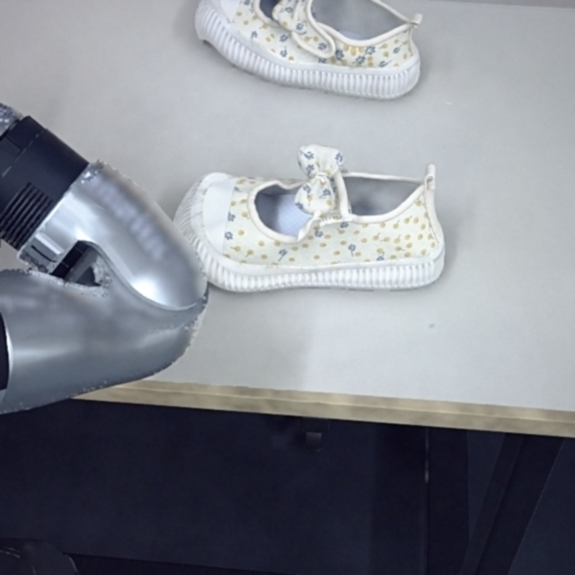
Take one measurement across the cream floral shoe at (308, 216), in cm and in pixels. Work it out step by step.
Actual size ≈ 17.4 cm
Opposite edges: (173, 219), (436, 215)
Apparent size = √((436 − 173)² + (219 − 215)²) = 263 px
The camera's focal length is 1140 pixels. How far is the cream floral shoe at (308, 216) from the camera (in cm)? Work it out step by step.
Depth = focal length × actual size / apparent size = 1140 × 17.4 / 263 = 75.4 cm
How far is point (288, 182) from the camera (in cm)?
77.7
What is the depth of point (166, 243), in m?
0.59
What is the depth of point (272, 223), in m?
0.79
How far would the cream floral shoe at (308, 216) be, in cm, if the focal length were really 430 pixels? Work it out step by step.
Depth = focal length × actual size / apparent size = 430 × 17.4 / 263 = 28.4 cm
